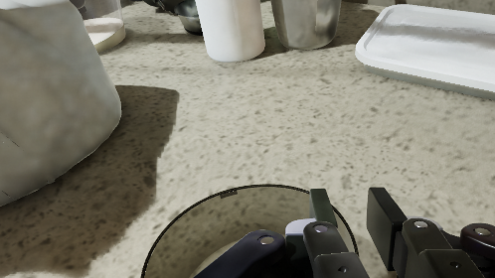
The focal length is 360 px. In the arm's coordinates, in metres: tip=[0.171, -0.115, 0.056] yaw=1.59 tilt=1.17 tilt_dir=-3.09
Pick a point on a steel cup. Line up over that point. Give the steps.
Steel cup: at (312, 13)
Where the gripper would land: (343, 241)
Gap right in the image ≈ 0.010 m (measured parallel to the ground, though from here the point appears left of the landing spot)
Gap up in the image ≈ 0.308 m
Image right, in the arm's axes = (cos(yaw), sin(yaw)) = (cos(1.59), sin(1.59)) = (-0.019, 1.000)
Image up, in the arm's axes = (-sin(yaw), cos(yaw)) = (-1.000, -0.019)
Move = gap right × image right + gap up × image up = 0.010 × (-0.019, 1.000) + 0.308 × (-1.000, -0.019) = (-0.308, 0.004) m
Goal = tip + move = (0.171, -0.115) + (-0.308, 0.004) = (-0.137, -0.111) m
Distance to move = √((-0.308)² + 0.004²) = 0.308 m
Lined up before the move (within 0.02 m)? 0.308 ≥ 0.02, so no
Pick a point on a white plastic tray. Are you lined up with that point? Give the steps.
White plastic tray: at (442, 53)
Where the gripper would land: (343, 241)
Gap right in the image ≈ 0.136 m
Gap up in the image ≈ 0.234 m
Image right, in the arm's axes = (cos(yaw), sin(yaw)) = (cos(1.59), sin(1.59)) = (-0.019, 1.000)
Image up, in the arm's axes = (-sin(yaw), cos(yaw)) = (-1.000, -0.019)
Move = gap right × image right + gap up × image up = 0.136 × (-0.019, 1.000) + 0.234 × (-1.000, -0.019) = (-0.237, 0.132) m
Goal = tip + move = (0.171, -0.115) + (-0.237, 0.132) = (-0.066, 0.017) m
Distance to move = √((-0.237)² + 0.132²) = 0.271 m
Lined up (within 0.02 m)? 0.271 ≥ 0.02, so no
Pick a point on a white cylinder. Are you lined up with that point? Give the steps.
White cylinder: at (231, 33)
Where the gripper would land: (343, 241)
Gap right in the image ≈ -0.082 m
Gap up in the image ≈ 0.294 m
Image right, in the arm's axes = (cos(yaw), sin(yaw)) = (cos(1.59), sin(1.59)) = (-0.019, 1.000)
Image up, in the arm's axes = (-sin(yaw), cos(yaw)) = (-1.000, -0.019)
Move = gap right × image right + gap up × image up = -0.082 × (-0.019, 1.000) + 0.294 × (-1.000, -0.019) = (-0.292, -0.088) m
Goal = tip + move = (0.171, -0.115) + (-0.292, -0.088) = (-0.121, -0.203) m
Distance to move = √((-0.292)² + (-0.088)²) = 0.305 m
Lined up (within 0.02 m)? 0.305 ≥ 0.02, so no
